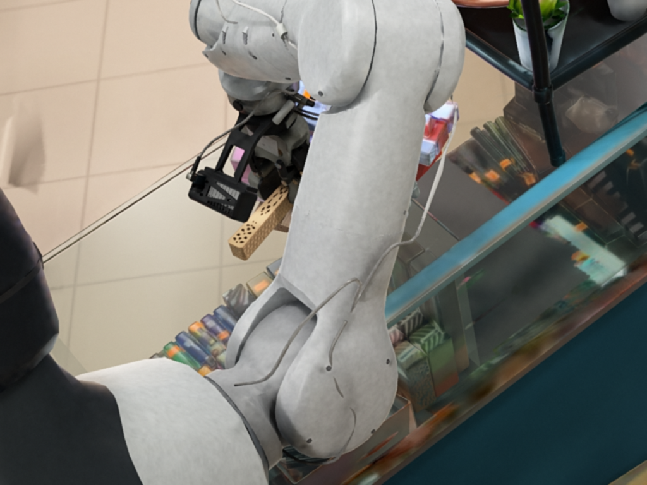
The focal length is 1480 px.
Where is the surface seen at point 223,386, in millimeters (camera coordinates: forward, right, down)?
(1216, -82, 119)

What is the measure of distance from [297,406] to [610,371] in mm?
1032

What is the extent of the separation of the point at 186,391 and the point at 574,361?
1.014 metres

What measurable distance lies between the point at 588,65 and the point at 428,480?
24.33 inches

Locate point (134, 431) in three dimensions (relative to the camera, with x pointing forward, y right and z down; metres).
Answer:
(1.084, -0.139, 0.138)

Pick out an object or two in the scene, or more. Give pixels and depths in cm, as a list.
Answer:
- beige wooden fan (238, 241): 159.9 cm

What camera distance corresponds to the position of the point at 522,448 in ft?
6.900

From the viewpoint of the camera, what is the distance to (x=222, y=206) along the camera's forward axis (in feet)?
4.949

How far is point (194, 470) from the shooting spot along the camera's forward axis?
43.47 inches

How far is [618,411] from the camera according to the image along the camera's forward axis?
7.303 feet

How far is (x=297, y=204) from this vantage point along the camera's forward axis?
1.206 m

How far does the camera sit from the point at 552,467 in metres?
2.197

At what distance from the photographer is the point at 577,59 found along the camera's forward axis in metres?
1.704

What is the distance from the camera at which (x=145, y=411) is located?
3.615 ft

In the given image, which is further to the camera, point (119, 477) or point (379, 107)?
point (379, 107)

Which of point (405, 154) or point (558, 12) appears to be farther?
point (558, 12)

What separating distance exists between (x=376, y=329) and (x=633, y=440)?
1.203m

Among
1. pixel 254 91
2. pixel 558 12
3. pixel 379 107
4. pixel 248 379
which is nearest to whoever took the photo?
pixel 379 107
